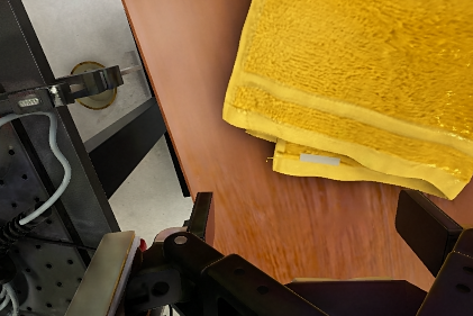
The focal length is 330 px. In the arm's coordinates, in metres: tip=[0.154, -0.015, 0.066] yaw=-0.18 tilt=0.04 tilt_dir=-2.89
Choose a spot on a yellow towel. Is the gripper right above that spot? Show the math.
Yellow towel: pixel (392, 77)
Going straight down, the gripper lands at: (285, 144)
Offset right in the image ≈ 0.068 m
Offset up in the image ≈ 0.048 m
Image right, in the arm's axes = (cos(yaw), sin(yaw)) = (cos(-0.18), sin(-0.18)) = (0.984, -0.179)
Image up, in the arm's axes = (-sin(yaw), cos(yaw)) = (0.179, 0.984)
Move = offset right * image right + offset up * image up = 0.068 * (0.984, -0.179) + 0.048 * (0.179, 0.984) = (0.076, 0.035) m
Goal = tip + move = (0.154, -0.015) + (0.076, 0.035) = (0.230, 0.020) m
Distance to move = sqrt(0.076^2 + 0.035^2) = 0.084 m
Lined up (within 0.02 m)? 0.084 >= 0.02, so no
